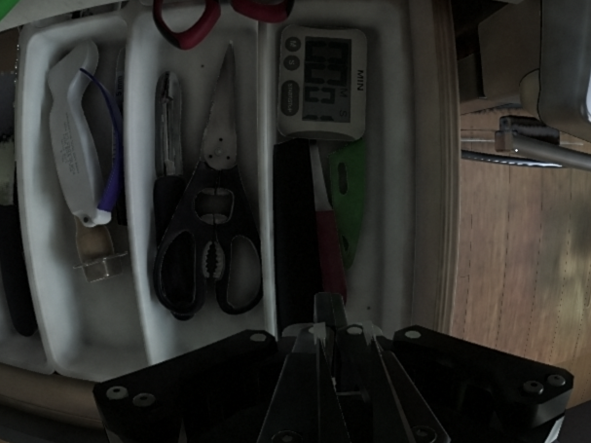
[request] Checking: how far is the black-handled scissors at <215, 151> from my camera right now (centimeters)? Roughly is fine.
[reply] 26 cm
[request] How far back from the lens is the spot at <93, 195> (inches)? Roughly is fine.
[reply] 9 in
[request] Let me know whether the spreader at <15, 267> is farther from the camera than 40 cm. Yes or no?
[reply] no
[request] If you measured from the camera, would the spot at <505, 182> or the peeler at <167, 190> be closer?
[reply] the peeler at <167, 190>
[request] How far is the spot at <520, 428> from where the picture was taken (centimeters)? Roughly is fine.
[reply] 7 cm
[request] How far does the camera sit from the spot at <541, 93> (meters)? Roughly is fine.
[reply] 0.14 m
